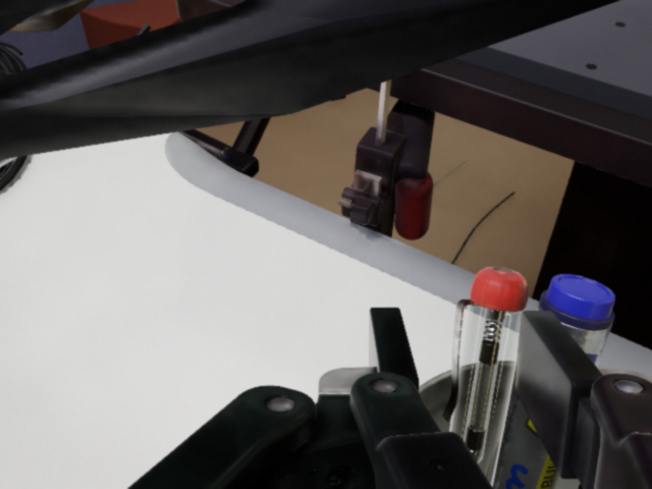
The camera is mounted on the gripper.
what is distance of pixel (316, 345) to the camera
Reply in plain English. Somewhere near 330 mm.
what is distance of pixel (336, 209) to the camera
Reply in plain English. Somewhere near 1466 mm.
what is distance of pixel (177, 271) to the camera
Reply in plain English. Somewhere near 364 mm.
